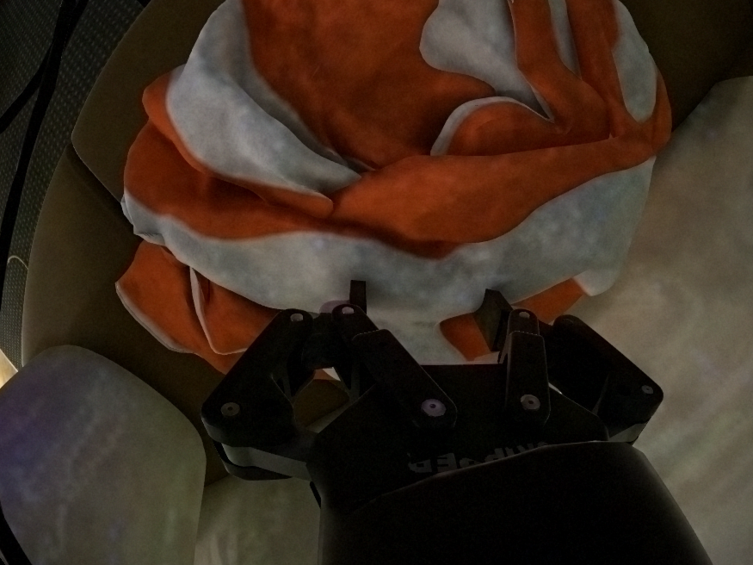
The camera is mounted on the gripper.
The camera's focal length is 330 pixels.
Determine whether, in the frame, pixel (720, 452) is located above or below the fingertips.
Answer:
below
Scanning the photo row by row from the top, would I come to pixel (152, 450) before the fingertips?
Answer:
no
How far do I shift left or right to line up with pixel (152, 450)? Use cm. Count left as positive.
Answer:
+30.0
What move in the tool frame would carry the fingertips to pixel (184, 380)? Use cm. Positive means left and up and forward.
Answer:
(+29.8, -21.8, +15.6)
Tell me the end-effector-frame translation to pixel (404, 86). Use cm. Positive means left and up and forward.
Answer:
(+0.8, +10.7, +3.0)
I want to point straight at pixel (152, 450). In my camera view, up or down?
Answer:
down
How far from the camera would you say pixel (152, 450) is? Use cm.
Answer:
29.1
